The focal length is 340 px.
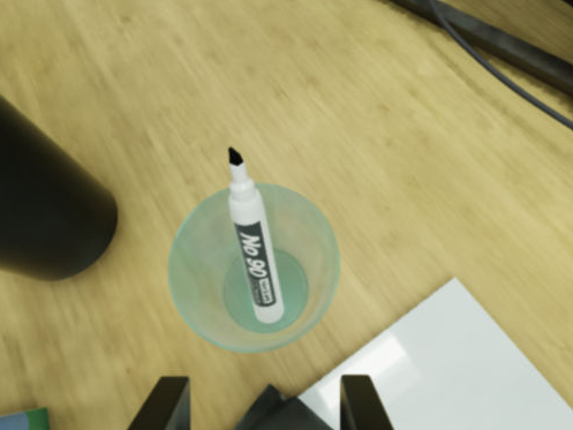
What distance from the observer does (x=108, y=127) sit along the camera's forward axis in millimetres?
281

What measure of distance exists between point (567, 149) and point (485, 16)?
14.7cm

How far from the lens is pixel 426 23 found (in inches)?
12.50

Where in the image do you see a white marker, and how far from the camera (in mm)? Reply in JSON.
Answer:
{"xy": [258, 242], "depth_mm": 168}

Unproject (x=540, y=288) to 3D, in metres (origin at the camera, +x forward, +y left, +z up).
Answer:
(0.229, -0.166, -0.048)

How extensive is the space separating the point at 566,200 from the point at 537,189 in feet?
0.065

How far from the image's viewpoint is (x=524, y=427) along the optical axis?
0.646 feet

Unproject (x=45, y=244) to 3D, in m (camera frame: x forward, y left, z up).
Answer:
(0.190, 0.137, -0.017)

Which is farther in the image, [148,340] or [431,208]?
[431,208]

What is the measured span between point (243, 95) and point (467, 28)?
200 mm

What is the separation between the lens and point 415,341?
214 mm

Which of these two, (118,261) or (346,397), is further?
(118,261)

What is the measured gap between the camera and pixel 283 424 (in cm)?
19.8

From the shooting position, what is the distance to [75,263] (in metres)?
0.221

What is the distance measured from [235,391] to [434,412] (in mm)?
116

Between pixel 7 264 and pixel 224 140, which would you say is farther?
pixel 224 140

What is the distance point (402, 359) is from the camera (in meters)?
0.210

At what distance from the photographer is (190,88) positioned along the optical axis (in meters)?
0.294
